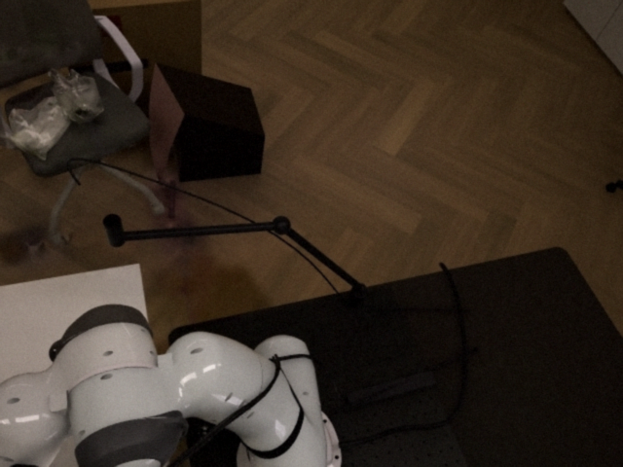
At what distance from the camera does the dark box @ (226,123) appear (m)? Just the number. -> 2.36
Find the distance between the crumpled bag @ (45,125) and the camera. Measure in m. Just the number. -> 2.09
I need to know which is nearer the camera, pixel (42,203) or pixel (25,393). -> pixel (25,393)
